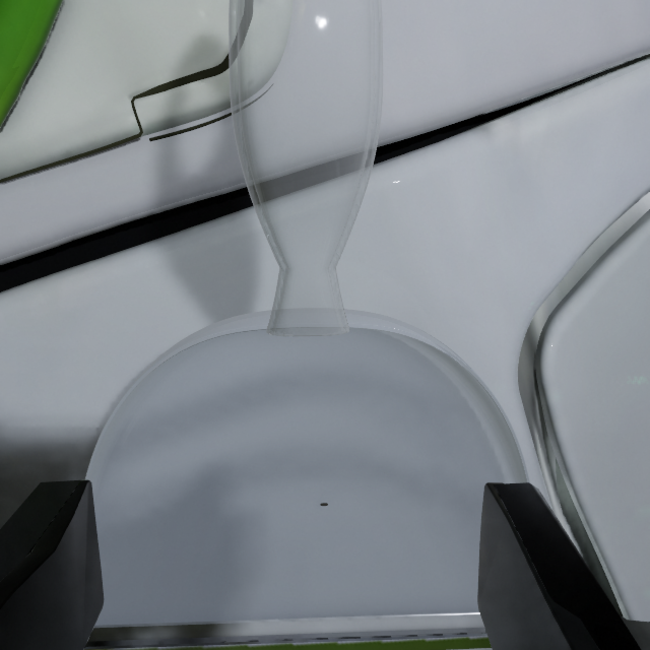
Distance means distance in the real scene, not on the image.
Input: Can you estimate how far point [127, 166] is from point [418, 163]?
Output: approx 11 centimeters
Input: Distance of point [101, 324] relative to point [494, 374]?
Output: It's about 16 centimeters.
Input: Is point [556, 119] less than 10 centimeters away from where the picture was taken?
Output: Nope
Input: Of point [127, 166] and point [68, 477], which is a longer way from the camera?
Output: My answer is point [68, 477].
